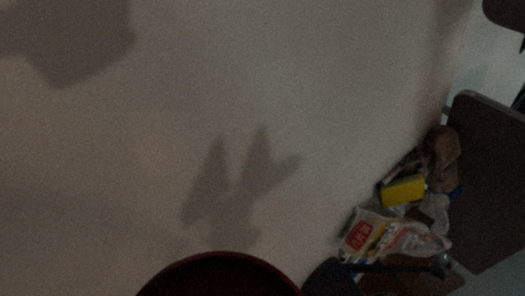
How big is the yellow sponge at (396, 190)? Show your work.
True size: about 11.1 cm
Opposite edges: (378, 195), (424, 184)
Size in pixels = sqrt((424 - 378)^2 + (195 - 184)^2) = 47 px
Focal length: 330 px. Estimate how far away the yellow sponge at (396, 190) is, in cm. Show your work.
Distance from the camera = focal length * true size / size in pixels = 330 * 11.1 / 47 = 77.9 cm
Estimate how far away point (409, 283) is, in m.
1.408
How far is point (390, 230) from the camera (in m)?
0.778
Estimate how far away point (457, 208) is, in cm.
115.2
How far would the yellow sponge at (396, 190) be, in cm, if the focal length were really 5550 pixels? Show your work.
Distance from the camera = focal length * true size / size in pixels = 5550 * 11.1 / 47 = 1310.7 cm
